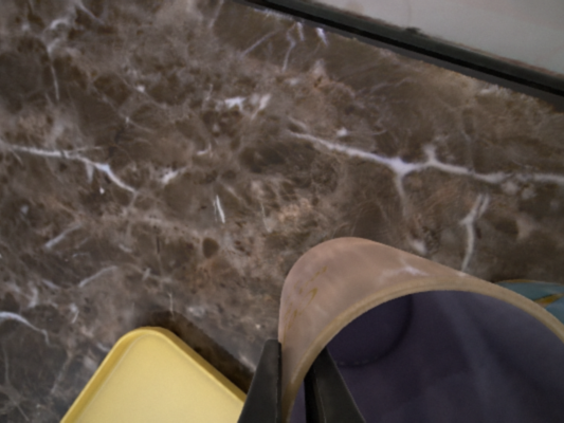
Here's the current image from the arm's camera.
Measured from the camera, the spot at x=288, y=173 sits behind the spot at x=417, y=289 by 0.188 metres.
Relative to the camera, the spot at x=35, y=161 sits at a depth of 0.295 metres.
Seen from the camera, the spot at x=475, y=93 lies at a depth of 0.252 metres.
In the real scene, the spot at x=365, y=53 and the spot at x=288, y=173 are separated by 0.129 metres, point to point.
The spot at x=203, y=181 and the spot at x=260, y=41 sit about 0.143 metres from each other.
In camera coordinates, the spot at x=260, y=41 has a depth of 0.281 metres.
